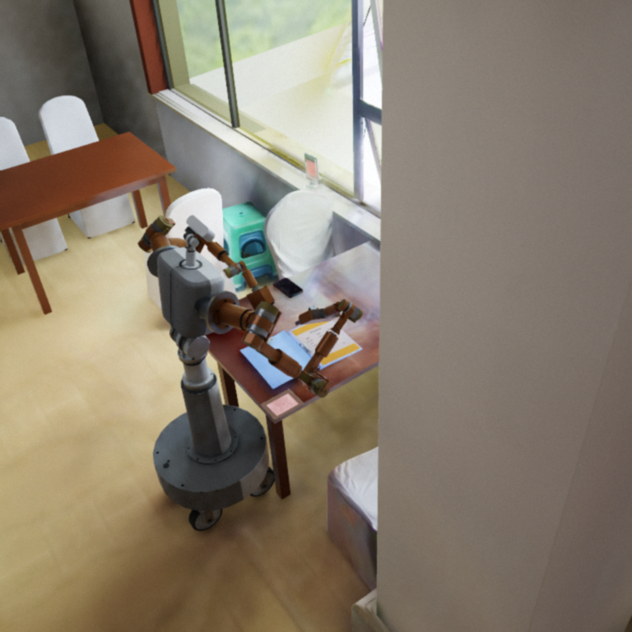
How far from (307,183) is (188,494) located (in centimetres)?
212.1

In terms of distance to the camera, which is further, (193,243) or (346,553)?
(346,553)

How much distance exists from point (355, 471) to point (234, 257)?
2108mm

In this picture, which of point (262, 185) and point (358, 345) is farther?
point (262, 185)

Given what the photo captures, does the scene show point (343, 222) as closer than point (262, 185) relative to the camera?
Yes

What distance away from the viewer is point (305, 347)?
10.393ft

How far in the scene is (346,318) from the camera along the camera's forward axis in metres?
2.798

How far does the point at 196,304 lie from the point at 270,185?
2.231 metres

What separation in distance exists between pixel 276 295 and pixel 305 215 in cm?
68.9

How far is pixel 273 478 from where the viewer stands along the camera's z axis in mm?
3449

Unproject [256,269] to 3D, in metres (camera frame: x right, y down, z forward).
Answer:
(-0.417, -0.325, 4.795)

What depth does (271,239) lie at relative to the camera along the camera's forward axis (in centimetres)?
389.4

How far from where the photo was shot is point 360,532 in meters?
2.911

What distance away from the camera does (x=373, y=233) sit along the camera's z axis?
385.3 cm

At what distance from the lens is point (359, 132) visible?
12.604 ft

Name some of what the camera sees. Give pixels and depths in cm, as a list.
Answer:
- pink rectangular card [283, 400]: 291.8 cm
- pink sign stand [312, 176]: 430.7 cm

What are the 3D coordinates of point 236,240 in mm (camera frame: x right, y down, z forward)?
(-534, -506, 4617)

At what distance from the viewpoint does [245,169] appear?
4916 mm
